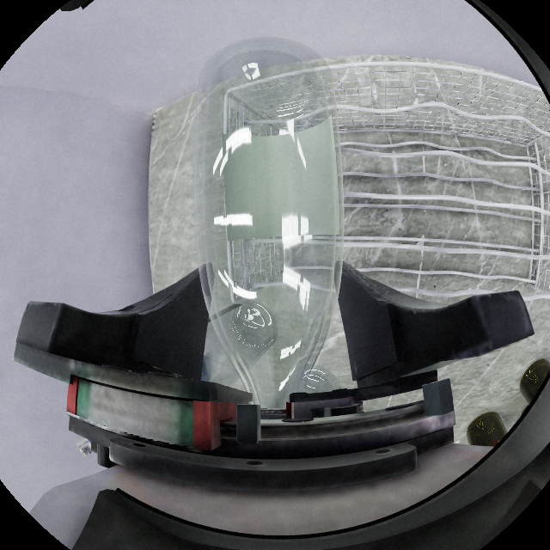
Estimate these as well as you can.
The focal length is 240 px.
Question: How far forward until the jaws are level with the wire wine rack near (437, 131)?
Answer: about 18.2cm

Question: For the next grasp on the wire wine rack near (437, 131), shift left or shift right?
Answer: right

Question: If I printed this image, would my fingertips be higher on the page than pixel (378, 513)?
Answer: yes

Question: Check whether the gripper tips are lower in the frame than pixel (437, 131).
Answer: yes

